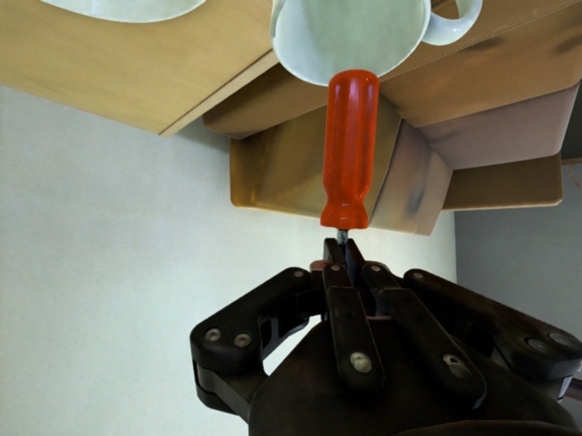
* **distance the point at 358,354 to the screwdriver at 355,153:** 99 mm
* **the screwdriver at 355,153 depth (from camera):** 137 mm
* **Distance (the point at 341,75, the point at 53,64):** 410 mm
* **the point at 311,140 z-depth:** 672 mm
